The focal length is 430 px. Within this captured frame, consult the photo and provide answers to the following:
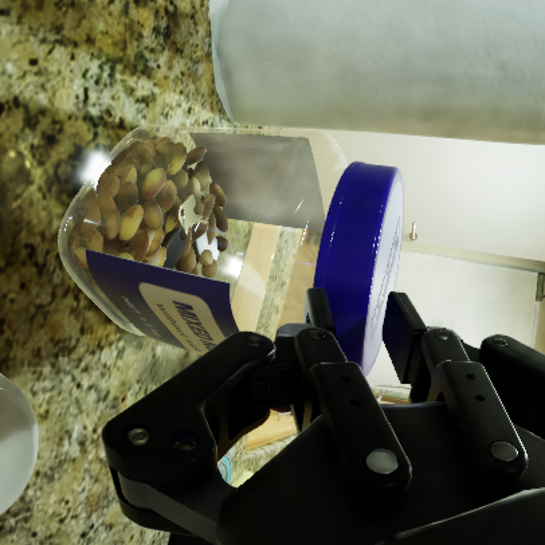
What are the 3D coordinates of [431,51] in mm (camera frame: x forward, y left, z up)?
(257, -114, 154)

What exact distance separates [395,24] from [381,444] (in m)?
0.285

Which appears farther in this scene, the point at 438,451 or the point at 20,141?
the point at 20,141

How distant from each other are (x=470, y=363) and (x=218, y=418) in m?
0.066

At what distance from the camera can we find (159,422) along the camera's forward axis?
0.275 feet

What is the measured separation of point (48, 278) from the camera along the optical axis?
223 millimetres

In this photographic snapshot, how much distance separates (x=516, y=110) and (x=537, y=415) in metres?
0.245

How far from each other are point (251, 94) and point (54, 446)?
31.2cm

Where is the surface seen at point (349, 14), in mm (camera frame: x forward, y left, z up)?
(267, -57, 187)

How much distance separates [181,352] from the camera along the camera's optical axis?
0.372m

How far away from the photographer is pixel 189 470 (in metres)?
0.075

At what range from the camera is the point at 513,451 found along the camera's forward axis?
69mm

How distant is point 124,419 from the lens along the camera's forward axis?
0.273ft

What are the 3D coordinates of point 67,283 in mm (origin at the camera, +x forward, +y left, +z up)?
(237, 123, -9)

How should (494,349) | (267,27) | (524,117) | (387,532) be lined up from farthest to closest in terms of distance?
(267,27)
(524,117)
(494,349)
(387,532)

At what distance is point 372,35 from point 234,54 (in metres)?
0.117

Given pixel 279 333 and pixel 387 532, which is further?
pixel 279 333

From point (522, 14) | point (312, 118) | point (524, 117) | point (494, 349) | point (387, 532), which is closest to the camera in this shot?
point (387, 532)

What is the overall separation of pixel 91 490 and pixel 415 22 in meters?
0.422

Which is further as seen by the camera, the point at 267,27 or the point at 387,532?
the point at 267,27

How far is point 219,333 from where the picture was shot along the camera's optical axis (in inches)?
8.01

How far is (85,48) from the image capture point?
8.11 inches

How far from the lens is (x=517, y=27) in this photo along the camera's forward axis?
22.6cm
